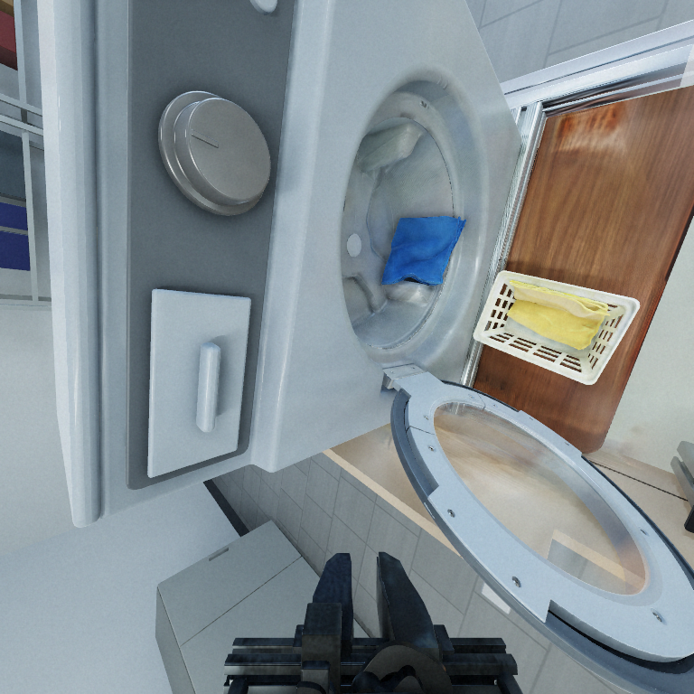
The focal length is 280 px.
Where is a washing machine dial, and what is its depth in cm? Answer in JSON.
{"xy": [192, 145], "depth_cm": 11.4}
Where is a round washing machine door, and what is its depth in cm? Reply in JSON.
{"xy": [496, 493], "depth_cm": 19.9}
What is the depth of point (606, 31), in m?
0.964
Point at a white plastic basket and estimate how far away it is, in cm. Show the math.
Pixel: (633, 305)
Edge pixels: (538, 365), (570, 284)
Size in the image = √((570 - 538)² + (365 - 284)²) = 87 px
Real size ≈ 10.2 cm
Distance from the camera = focal length · real size / size in the image = 280 · 10.2 / 87 = 32.8 cm
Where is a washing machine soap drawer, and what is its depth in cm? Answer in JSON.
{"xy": [188, 331], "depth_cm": 14.5}
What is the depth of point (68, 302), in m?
0.115
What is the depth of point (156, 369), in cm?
13.9
